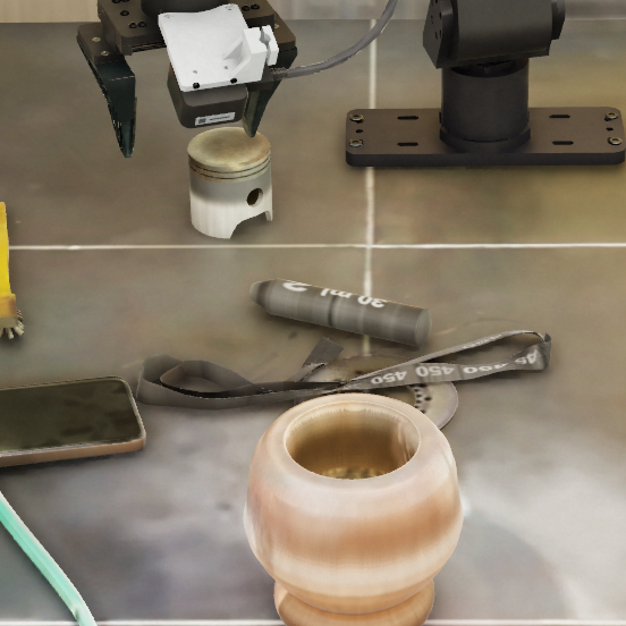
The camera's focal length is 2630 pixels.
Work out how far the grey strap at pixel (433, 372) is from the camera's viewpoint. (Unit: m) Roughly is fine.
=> 1.6 metres.
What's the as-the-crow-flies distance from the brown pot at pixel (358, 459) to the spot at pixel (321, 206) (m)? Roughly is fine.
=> 0.4 metres.
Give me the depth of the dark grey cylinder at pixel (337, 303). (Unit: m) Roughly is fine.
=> 1.7 metres.
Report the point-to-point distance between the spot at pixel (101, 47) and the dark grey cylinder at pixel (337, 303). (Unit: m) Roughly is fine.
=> 0.2 metres.
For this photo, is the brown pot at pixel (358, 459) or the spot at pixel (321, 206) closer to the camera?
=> The brown pot at pixel (358, 459).
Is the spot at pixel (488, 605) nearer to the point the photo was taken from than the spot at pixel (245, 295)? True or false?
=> True.
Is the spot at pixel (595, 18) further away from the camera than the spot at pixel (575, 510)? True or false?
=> True.
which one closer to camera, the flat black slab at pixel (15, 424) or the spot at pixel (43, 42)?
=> The flat black slab at pixel (15, 424).
